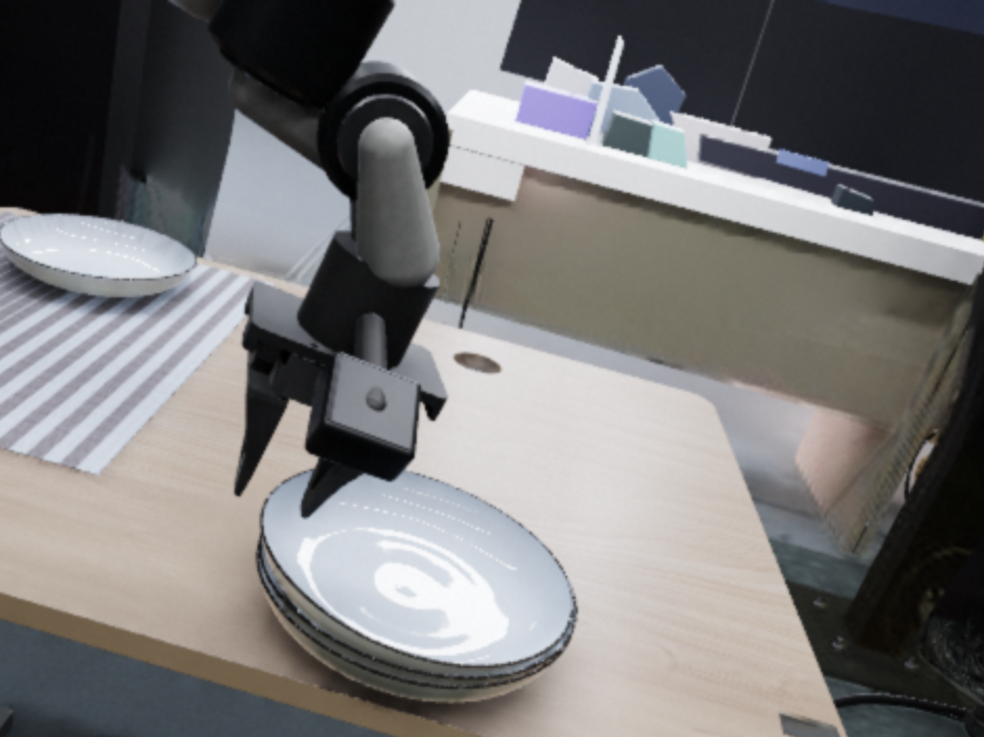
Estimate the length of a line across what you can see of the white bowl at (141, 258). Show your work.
Physical size: about 17.7 cm
Edge pixels: (0, 240), (192, 272)
Size in pixels = sqrt((192 - 0)^2 + (272 - 240)^2) = 195 px
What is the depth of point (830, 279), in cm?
208.1
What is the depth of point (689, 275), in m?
2.13
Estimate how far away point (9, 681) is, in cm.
132.3
